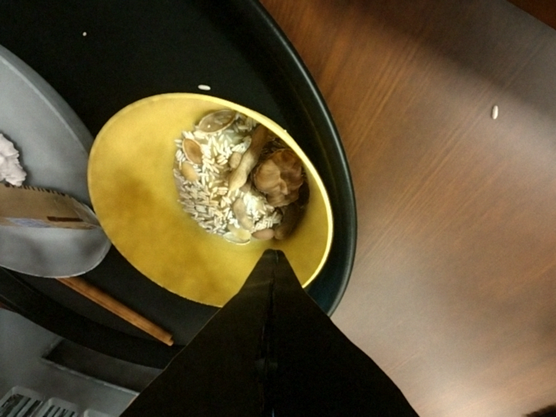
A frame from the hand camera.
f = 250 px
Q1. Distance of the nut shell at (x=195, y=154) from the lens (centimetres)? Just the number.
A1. 14.4

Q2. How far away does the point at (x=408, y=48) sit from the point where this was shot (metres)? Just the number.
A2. 0.115

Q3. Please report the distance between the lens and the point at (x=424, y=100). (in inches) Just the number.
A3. 4.9

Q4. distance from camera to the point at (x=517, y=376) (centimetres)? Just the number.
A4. 22.2

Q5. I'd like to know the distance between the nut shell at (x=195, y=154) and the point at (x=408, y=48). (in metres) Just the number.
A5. 0.121

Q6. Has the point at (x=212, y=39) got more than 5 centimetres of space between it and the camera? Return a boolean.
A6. true

